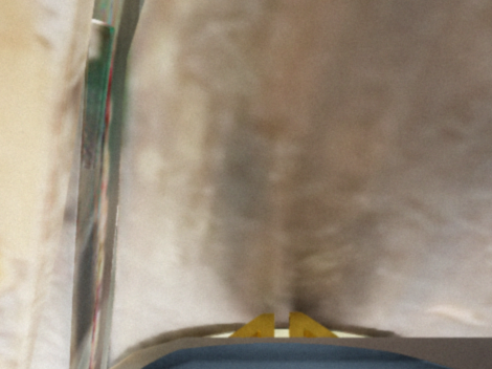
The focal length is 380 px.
how far ahead of the gripper tips is the surface at [164, 251] along its axis
In inches, please.
Answer: 0.3in
What advance is still needed to bring the fingertips level with the surface at [489, 23] (inches)?
Answer: 0.7in
State the lateral offset of the surface at [164, 251] with respect to the gripper tips. In inches, please.
Answer: left by 1.3in
You're trying to reach the surface at [489, 23]. Move left or right?
Answer: right
